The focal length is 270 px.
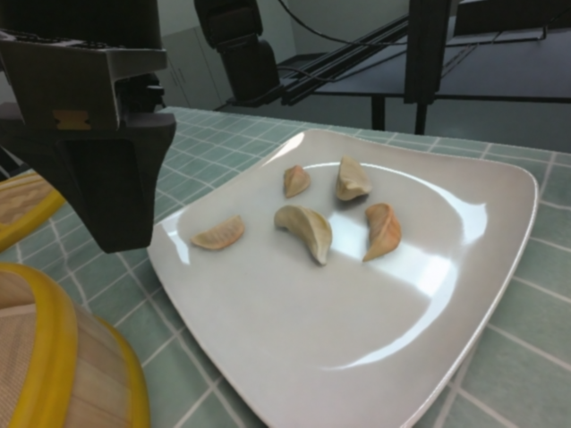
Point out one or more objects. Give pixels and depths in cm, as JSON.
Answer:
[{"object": "orange dumpling", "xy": [379, 237], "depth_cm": 17.3}]

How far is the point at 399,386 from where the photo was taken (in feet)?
0.39

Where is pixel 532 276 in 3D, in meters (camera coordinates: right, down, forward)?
(0.145, 0.037, 0.157)

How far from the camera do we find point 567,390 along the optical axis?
0.380 ft

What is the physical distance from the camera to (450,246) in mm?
178

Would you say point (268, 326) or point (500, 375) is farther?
point (268, 326)

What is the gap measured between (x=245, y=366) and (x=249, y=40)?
1.580 ft

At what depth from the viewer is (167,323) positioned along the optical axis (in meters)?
0.19

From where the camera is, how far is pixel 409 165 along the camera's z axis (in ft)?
0.82

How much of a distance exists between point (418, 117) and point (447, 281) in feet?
3.77

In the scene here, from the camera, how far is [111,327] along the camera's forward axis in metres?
0.18

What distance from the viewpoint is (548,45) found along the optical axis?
47.9 centimetres

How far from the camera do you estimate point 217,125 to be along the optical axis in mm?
491

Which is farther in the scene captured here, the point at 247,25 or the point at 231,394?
the point at 247,25

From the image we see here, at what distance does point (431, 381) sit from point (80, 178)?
16.9cm

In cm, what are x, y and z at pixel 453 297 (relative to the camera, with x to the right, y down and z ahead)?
(9.5, 4.7, 15.0)

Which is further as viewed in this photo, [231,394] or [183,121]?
[183,121]

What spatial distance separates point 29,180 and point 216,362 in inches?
18.82
